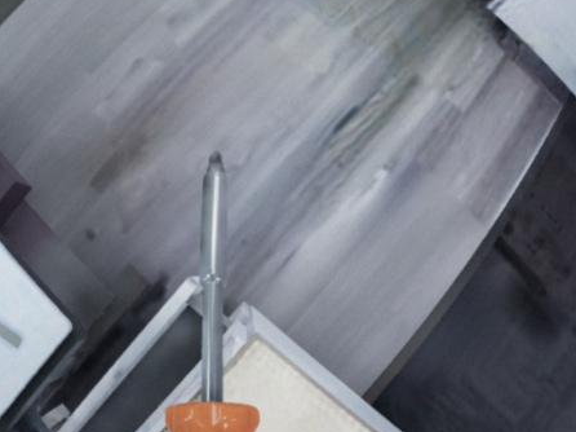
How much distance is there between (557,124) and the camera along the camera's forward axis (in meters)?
1.24

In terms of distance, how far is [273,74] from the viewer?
116.9 cm

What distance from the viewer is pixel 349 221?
44.57 inches

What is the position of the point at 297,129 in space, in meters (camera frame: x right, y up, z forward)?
(0.028, 0.234, 1.153)

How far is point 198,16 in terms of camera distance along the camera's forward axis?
3.861ft

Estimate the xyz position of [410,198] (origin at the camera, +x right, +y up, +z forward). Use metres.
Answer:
(0.338, 0.051, 1.156)

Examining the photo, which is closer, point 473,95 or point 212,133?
point 212,133

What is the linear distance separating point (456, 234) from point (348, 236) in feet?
1.06

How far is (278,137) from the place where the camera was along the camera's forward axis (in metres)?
1.15

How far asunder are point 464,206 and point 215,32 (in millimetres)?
874

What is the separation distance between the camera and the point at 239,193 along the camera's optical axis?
1116 mm

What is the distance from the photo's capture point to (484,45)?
125.3cm

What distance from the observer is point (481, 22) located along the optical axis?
1266 mm

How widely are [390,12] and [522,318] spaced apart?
101.7 cm

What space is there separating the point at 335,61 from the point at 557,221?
85.4 cm

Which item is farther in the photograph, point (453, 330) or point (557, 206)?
point (557, 206)

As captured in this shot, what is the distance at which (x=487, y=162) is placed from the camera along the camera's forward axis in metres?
1.20

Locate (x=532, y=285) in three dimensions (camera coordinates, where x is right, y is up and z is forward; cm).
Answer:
(75.6, -19.5, 116.1)

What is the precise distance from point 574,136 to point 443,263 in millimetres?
700

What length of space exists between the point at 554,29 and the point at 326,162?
2.741ft

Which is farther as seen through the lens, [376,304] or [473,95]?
[473,95]
